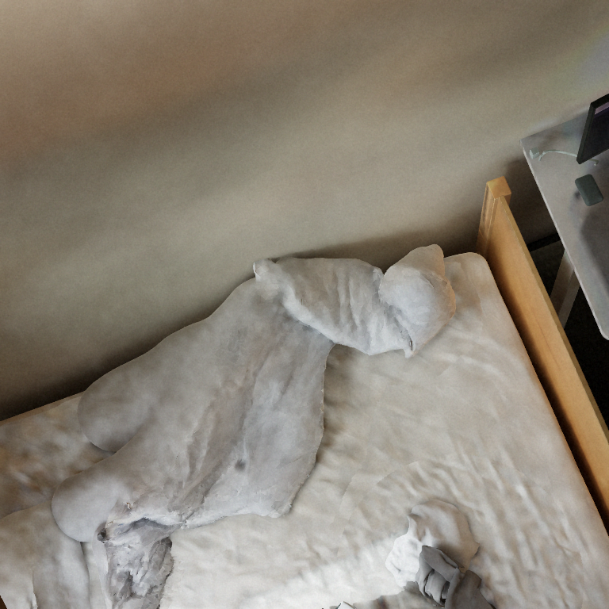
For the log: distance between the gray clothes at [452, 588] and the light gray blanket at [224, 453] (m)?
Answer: around 0.84 metres
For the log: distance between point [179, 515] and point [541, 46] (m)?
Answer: around 1.83 metres
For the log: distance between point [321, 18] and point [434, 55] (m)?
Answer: around 0.47 metres
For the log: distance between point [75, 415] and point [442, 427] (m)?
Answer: around 1.25 metres
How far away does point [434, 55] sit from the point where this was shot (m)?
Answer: around 3.23 metres
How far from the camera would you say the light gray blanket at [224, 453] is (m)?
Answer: around 4.01 metres
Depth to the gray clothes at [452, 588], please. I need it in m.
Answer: around 3.85 metres
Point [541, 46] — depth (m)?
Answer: around 3.41 metres
